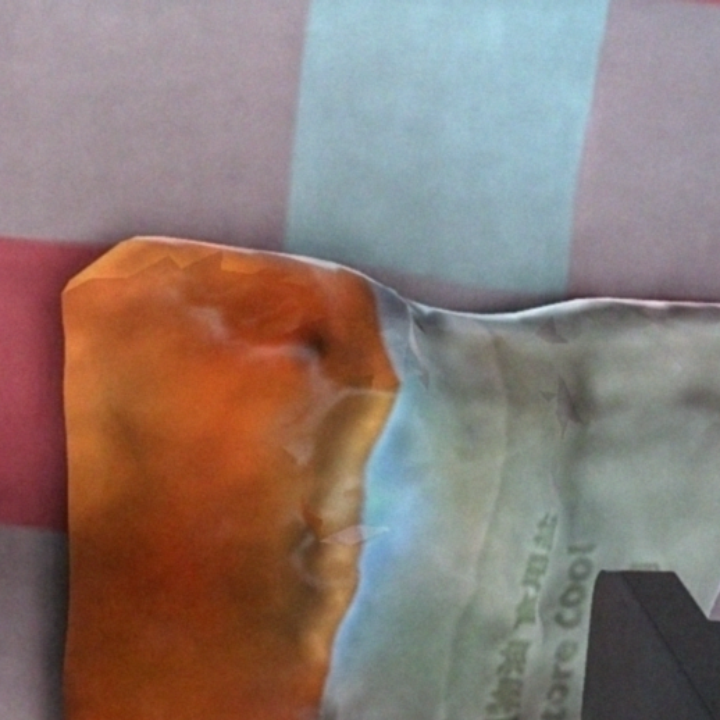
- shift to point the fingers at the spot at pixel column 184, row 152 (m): left by 0.007; up by 0.041
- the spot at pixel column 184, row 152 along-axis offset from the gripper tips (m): 0.065
